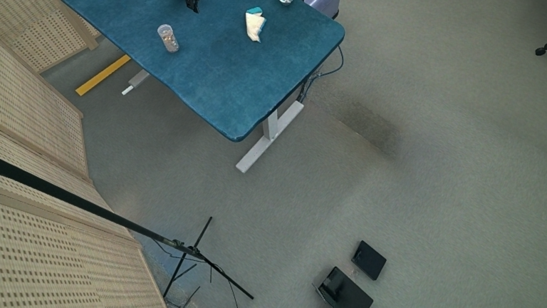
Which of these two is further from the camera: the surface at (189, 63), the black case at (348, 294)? the black case at (348, 294)
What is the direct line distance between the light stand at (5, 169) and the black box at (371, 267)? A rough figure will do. about 1.6 metres
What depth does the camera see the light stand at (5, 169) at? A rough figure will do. about 0.4 metres
